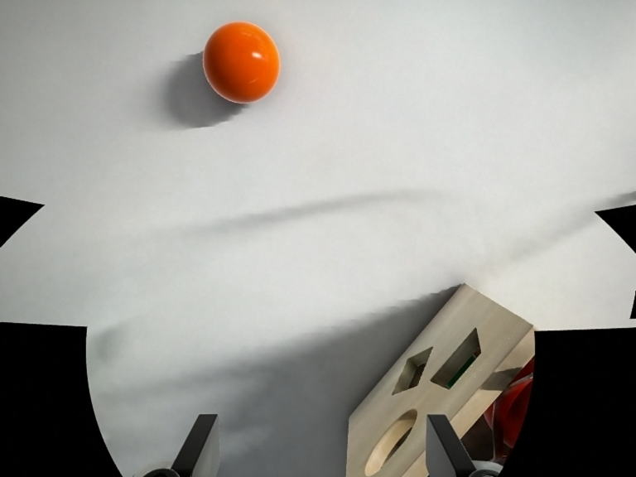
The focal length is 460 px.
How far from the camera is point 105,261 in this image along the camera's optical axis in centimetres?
35.8

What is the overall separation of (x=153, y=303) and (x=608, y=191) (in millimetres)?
357

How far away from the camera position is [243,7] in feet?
1.104

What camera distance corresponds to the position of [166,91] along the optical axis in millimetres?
344

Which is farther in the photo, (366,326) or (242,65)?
(366,326)

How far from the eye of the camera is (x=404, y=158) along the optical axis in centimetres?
34.2

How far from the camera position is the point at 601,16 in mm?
327

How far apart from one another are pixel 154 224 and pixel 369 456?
0.745 ft

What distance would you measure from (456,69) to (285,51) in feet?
0.417

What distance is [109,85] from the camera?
345mm

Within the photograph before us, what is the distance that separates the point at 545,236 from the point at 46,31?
407 millimetres

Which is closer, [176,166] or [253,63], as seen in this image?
[253,63]

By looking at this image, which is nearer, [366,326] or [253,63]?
[253,63]

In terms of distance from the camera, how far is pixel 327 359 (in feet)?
1.174

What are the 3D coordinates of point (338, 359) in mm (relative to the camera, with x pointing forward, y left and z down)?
(358, -16, 95)

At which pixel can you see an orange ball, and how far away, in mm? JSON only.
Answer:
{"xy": [241, 75], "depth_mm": 295}

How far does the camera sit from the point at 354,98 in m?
0.339

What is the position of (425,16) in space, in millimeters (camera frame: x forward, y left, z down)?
(332, -78, -162)
